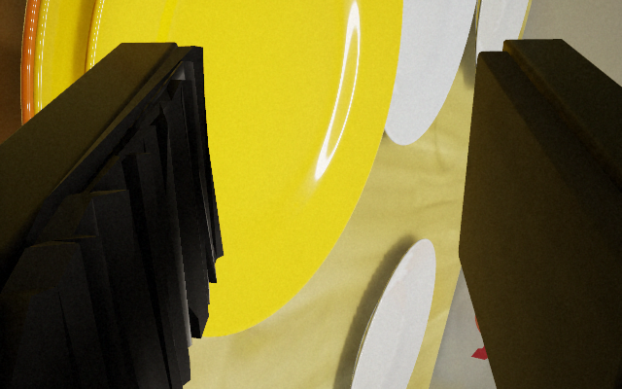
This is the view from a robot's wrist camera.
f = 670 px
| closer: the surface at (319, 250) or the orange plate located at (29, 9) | the orange plate located at (29, 9) |
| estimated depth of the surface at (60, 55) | 11.7 centimetres |
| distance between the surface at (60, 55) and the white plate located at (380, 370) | 35.7 centimetres |
